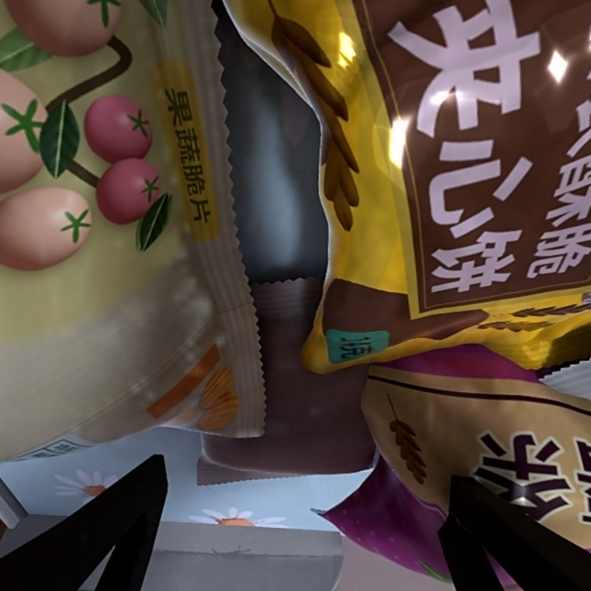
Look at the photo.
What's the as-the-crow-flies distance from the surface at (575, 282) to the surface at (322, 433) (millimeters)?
78 millimeters
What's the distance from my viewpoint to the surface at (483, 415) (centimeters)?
8.7 centimeters
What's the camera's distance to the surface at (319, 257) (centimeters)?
10.2 centimeters
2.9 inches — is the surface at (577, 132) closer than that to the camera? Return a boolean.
true
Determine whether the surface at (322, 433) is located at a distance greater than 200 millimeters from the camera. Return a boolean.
false
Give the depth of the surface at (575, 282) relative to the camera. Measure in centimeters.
5.7 centimeters
